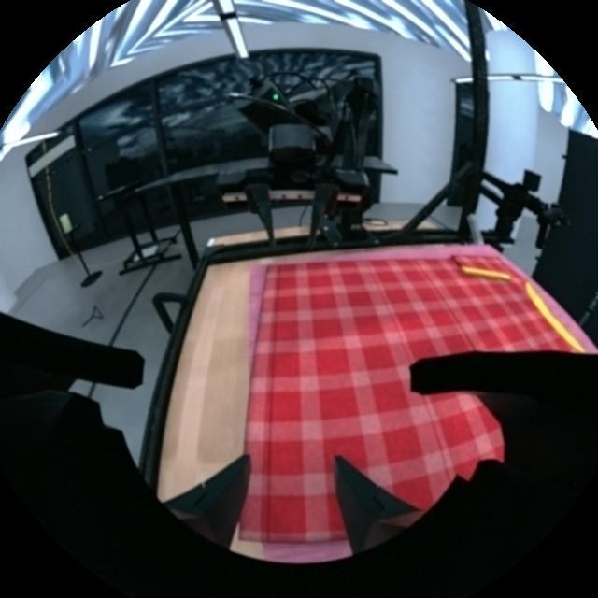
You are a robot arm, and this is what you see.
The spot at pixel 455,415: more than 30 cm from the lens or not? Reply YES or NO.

NO.

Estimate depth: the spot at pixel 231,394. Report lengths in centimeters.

28.3 cm.

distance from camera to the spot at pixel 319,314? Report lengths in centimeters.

24.2 cm.

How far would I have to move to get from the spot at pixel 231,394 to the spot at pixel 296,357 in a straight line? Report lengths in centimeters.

14.0 cm.

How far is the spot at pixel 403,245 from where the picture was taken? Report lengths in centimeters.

57.8 cm.

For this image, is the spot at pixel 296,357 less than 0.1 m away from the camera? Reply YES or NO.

NO.

